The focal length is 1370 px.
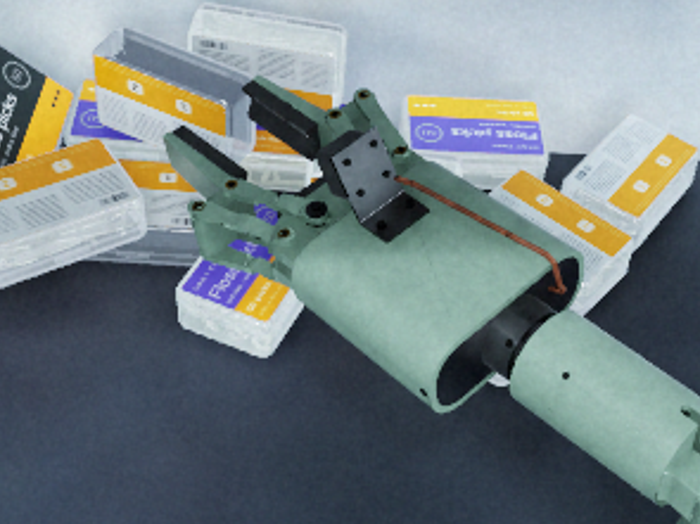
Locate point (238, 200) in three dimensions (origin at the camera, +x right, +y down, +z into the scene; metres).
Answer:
(-0.051, -0.029, 0.658)

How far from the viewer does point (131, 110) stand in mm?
792

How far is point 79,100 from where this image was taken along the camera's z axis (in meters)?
0.830

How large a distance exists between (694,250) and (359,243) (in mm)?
287

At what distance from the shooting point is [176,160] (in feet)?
2.292

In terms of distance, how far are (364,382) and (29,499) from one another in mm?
177

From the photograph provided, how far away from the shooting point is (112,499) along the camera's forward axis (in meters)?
0.680

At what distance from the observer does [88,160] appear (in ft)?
2.473

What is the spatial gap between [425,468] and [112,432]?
6.21 inches

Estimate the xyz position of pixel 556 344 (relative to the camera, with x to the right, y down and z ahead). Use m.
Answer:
(0.086, 0.035, 0.568)

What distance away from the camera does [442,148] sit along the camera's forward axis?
0.824 m

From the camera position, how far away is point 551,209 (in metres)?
0.794

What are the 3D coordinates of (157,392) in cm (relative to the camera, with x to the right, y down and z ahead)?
(-9.8, 6.8, 72.6)

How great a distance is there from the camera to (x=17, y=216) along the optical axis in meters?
0.723

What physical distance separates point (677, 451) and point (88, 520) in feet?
0.962

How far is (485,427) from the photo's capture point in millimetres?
721
